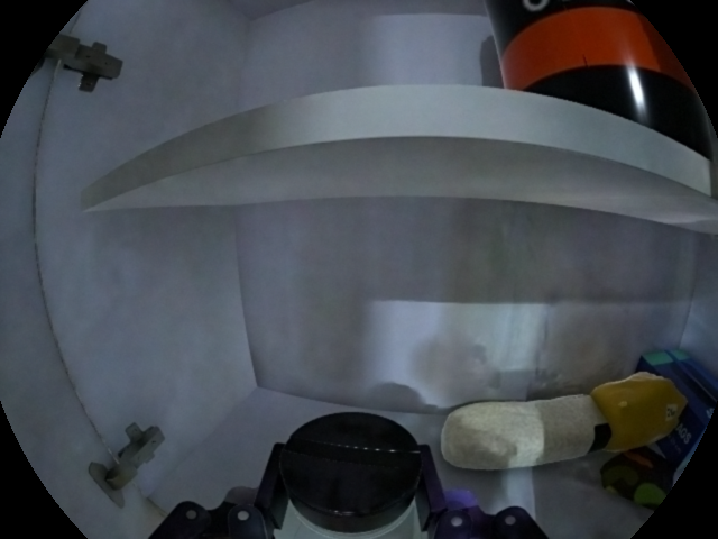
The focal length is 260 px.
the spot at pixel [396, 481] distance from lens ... 3 in
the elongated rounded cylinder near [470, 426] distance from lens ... 10 in
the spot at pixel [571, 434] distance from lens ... 7 in
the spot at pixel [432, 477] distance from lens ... 3 in
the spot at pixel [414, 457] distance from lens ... 3 in
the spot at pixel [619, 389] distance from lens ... 7 in
